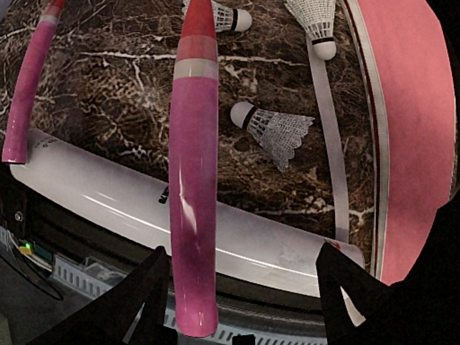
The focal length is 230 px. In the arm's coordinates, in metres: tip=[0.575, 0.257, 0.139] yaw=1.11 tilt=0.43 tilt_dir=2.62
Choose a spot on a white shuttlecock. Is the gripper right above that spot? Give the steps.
White shuttlecock: at (250, 114)
Where the gripper would land: (232, 199)
Gap right in the picture ≈ 0.017 m
Gap up in the picture ≈ 0.085 m
Picture right, in the arm's axes = (cos(yaw), sin(yaw)) = (cos(1.11), sin(1.11)) = (0.445, 0.896)
Picture up, in the arm's axes = (-sin(yaw), cos(yaw)) = (-0.896, 0.445)
Move = gap right × picture right + gap up × picture up = 0.017 × (0.445, 0.896) + 0.085 × (-0.896, 0.445) = (-0.069, 0.053) m
New position = tip + move = (0.575, 0.257) + (-0.069, 0.053) = (0.506, 0.310) m
Distance to move = √((-0.069)² + 0.053²) = 0.087 m
Lined up (within 0.02 m)? 0.087 ≥ 0.02, so no
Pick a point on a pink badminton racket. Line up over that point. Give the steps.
Pink badminton racket: at (189, 240)
Where the gripper would land: (232, 199)
Gap right in the picture ≈ -0.027 m
Gap up in the picture ≈ 0.003 m
Picture right, in the arm's axes = (cos(yaw), sin(yaw)) = (cos(1.11), sin(1.11)) = (0.445, 0.896)
Picture up, in the arm's axes = (-sin(yaw), cos(yaw)) = (-0.896, 0.445)
Move = gap right × picture right + gap up × picture up = -0.027 × (0.445, 0.896) + 0.003 × (-0.896, 0.445) = (-0.015, -0.023) m
New position = tip + move = (0.575, 0.257) + (-0.015, -0.023) = (0.560, 0.234) m
Distance to move = √((-0.015)² + (-0.023)²) = 0.027 m
Lined up before moving (within 0.02 m)? 0.027 ≥ 0.02, so no
